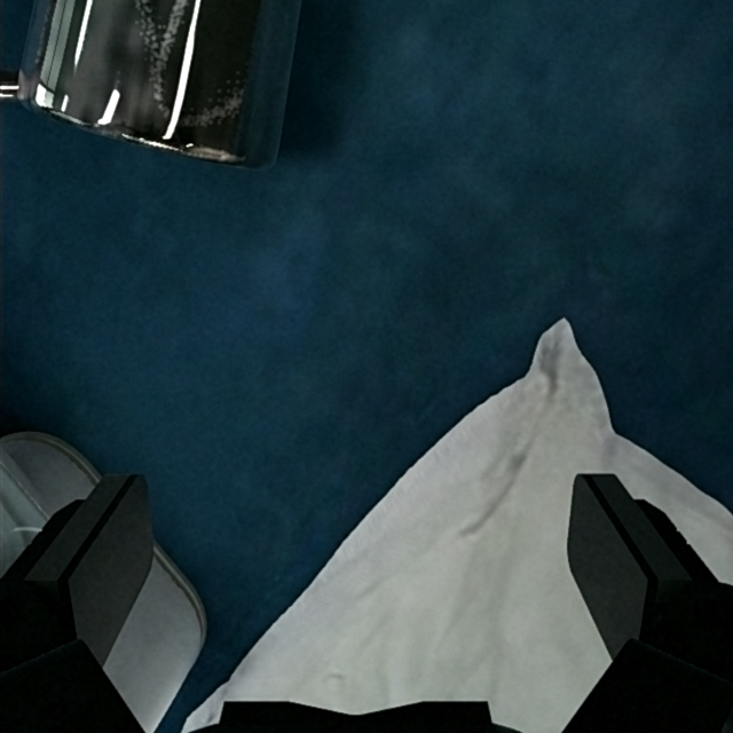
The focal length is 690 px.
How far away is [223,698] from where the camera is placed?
12.19 inches

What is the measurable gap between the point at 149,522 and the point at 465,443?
13.8cm

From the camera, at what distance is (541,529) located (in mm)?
262

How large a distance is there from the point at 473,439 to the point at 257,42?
5.85 inches

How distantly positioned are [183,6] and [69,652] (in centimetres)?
13.9

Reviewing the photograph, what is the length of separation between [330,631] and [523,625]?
0.261ft

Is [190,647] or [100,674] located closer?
[100,674]

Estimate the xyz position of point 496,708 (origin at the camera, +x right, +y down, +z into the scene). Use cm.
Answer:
(5.5, 14.5, 29.3)

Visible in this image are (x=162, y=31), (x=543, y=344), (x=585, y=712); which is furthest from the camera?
(x=543, y=344)

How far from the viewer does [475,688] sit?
29.2cm

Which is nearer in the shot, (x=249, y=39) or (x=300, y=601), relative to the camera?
(x=249, y=39)

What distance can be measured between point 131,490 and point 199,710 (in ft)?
0.760

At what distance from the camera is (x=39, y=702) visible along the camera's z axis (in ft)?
0.237

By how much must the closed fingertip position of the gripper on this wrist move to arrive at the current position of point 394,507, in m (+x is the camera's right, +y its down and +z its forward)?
(0.012, 0.026, 0.119)

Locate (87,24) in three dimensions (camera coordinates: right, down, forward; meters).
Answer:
(-0.064, -0.078, 0.158)

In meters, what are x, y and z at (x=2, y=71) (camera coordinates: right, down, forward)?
(-0.092, -0.075, 0.175)

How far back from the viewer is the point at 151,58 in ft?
0.523

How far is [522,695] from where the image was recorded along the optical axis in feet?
0.949

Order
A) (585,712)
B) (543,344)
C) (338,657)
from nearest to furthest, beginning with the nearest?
(585,712) < (543,344) < (338,657)

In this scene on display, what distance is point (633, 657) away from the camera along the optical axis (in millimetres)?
78

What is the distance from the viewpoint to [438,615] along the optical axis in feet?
0.921

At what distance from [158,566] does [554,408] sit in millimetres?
171

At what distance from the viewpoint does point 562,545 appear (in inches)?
10.35

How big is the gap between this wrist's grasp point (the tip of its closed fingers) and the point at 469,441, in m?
0.113

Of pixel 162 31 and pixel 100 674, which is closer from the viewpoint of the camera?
pixel 100 674

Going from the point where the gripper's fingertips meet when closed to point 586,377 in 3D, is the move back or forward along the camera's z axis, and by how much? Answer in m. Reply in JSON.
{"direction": "forward", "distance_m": 0.093}

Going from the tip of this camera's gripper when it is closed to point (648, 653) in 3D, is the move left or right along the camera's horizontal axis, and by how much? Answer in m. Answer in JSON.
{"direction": "right", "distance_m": 0.033}
